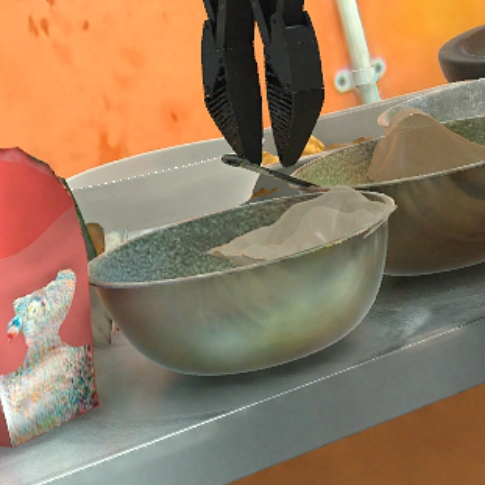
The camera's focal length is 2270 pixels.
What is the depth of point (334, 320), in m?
1.348
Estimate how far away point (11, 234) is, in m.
1.311
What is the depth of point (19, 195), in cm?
131.8
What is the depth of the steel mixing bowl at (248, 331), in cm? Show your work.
Actual span ≈ 16.7 cm
Opposite edges: (113, 321), (386, 253)
Apparent span = √((386 − 113)² + (321 − 253)²) = 281 px
Distance from the camera = focal length × actual span / apparent span = 2270 × 16.7 / 281 = 134.9 cm
